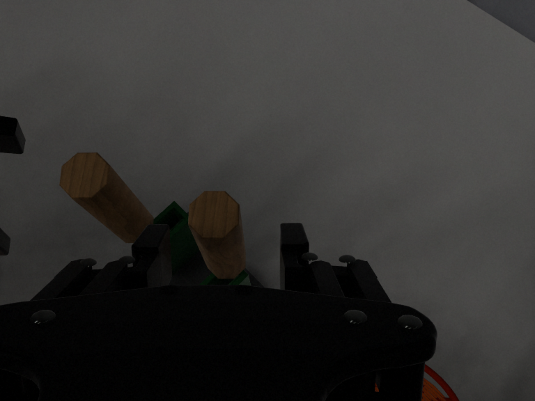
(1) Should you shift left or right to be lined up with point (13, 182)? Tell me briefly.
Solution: Hmm, left.
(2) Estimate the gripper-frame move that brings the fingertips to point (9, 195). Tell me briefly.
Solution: Move 15.6 cm left, 3.0 cm down and 17.5 cm forward.
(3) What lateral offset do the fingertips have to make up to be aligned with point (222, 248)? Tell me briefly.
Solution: 0.2 cm left to line up with point (222, 248).
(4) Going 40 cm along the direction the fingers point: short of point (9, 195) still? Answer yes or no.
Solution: No
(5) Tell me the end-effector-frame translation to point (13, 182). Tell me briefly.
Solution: Go 15.4 cm left, 2.2 cm down and 18.0 cm forward.
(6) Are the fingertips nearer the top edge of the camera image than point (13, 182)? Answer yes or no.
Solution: No.
